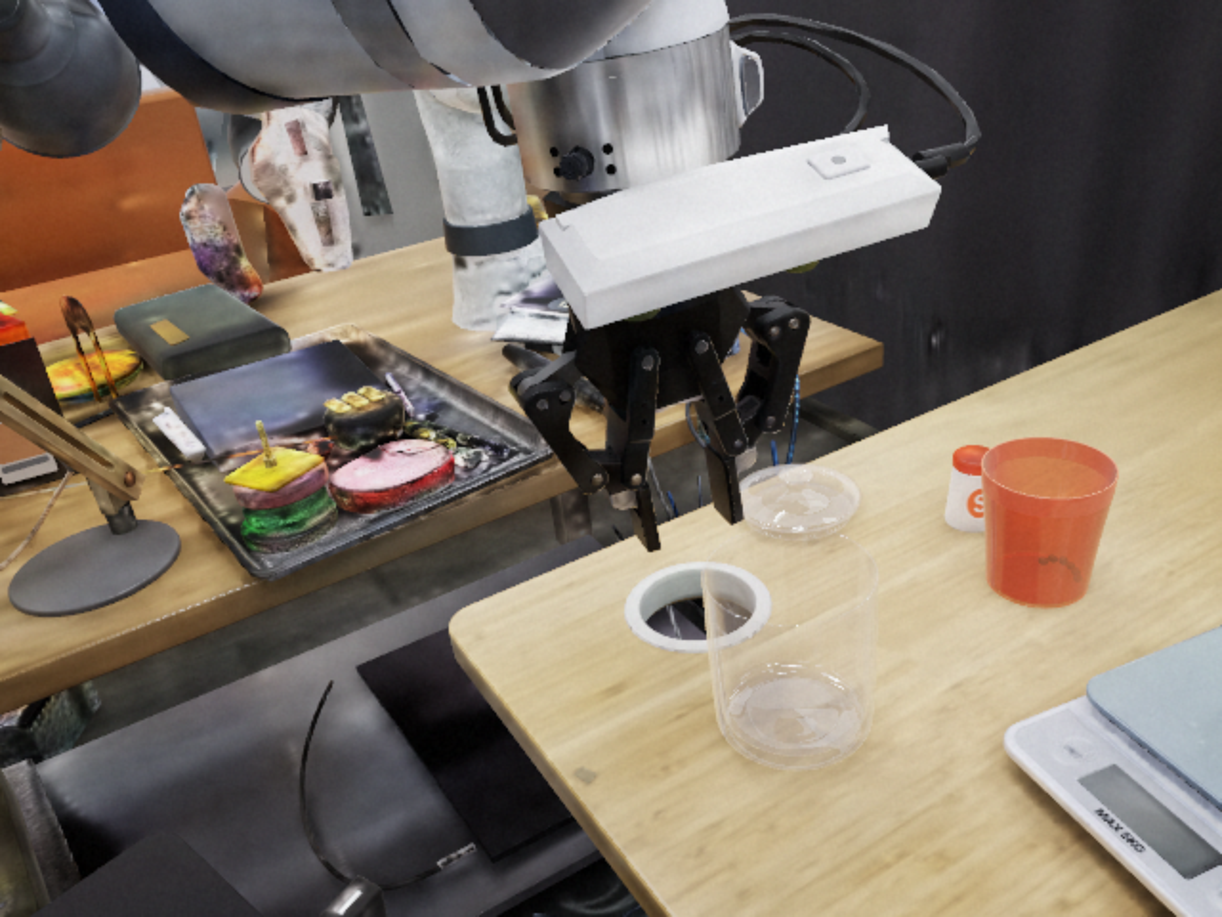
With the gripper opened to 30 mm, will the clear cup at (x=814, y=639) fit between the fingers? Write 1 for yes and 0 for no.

0

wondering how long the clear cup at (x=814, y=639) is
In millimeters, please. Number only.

127

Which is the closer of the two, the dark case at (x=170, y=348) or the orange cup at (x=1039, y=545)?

orange cup

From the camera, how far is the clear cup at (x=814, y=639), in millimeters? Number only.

485

